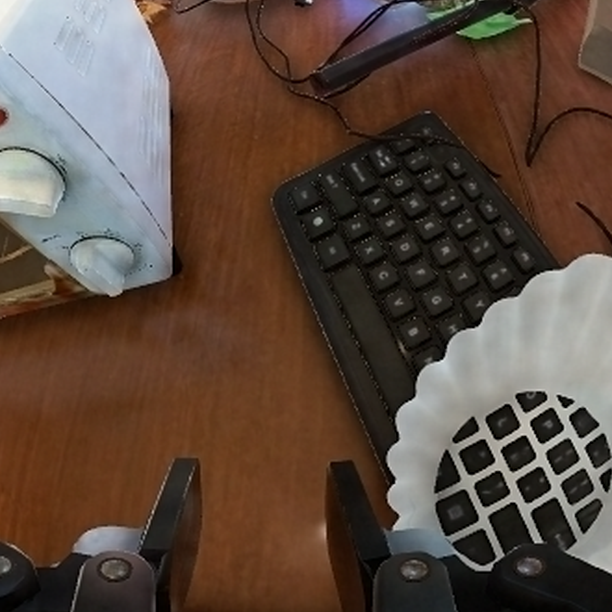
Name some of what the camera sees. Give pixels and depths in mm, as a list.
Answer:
- white toaster oven [86,199]: 187 mm

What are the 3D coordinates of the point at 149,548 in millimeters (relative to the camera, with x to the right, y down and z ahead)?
(-26, 46, 66)

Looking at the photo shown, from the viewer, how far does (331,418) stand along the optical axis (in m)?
0.237

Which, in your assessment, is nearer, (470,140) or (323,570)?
(323,570)

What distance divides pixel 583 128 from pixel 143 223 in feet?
1.075

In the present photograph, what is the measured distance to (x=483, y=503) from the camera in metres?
0.186

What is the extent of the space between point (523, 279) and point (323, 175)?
0.147 meters

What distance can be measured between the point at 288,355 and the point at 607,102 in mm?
327

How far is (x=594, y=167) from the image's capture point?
0.255 meters

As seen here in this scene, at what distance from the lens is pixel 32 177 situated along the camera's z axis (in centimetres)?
15.8

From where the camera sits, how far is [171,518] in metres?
0.076

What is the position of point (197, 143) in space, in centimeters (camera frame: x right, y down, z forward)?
(-9.6, -14.1, 34.5)

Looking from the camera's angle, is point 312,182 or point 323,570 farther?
point 312,182

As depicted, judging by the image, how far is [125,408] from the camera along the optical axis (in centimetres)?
26.2

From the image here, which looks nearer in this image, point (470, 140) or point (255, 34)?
point (470, 140)

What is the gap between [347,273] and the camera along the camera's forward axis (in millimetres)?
249

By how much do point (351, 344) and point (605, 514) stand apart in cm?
16.9

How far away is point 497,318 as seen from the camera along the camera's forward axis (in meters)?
0.174
